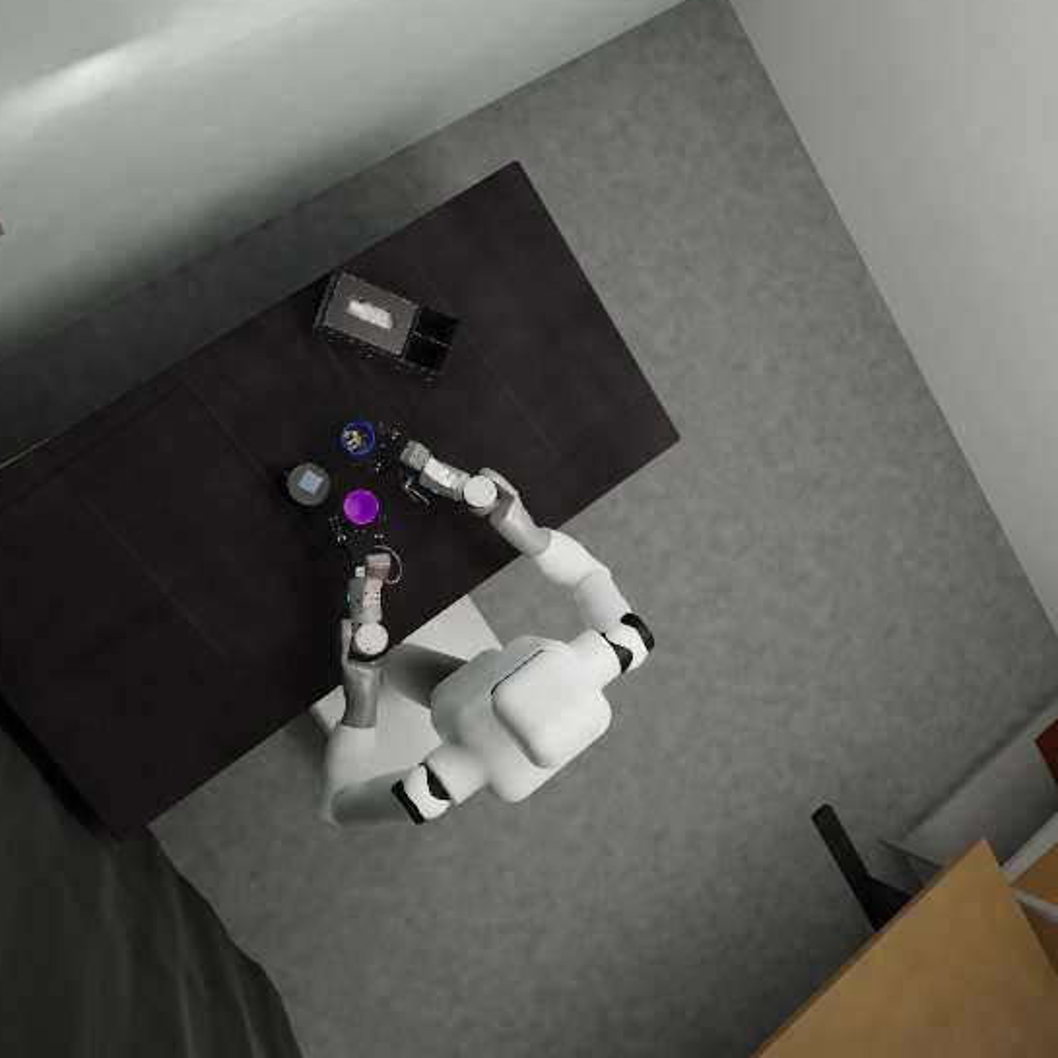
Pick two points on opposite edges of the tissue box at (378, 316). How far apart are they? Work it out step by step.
Physical span ≈ 16.0 cm
Edge pixels: (332, 298), (409, 329)
Span in the image = √((409 − 332)² + (329 − 298)²) = 83 px
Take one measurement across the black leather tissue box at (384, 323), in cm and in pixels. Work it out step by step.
Physical span ≈ 27.1 cm
Edge pixels: (322, 299), (450, 350)
Span in the image = √((450 − 322)² + (350 − 299)²) = 138 px
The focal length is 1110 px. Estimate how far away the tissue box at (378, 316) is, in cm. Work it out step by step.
Depth = focal length × physical span ÷ span in the image = 1110 × 16.0 ÷ 83 = 214.0 cm
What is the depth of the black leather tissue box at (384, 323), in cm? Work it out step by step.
Depth = focal length × physical span ÷ span in the image = 1110 × 27.1 ÷ 138 = 218.0 cm
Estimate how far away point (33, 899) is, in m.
1.574
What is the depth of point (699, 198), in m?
3.522
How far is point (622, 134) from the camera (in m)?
3.406
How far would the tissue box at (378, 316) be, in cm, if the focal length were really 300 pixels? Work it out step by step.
Depth = focal length × physical span ÷ span in the image = 300 × 16.0 ÷ 83 = 57.8 cm
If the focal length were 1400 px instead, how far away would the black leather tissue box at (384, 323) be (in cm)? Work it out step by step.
Depth = focal length × physical span ÷ span in the image = 1400 × 27.1 ÷ 138 = 274.9 cm
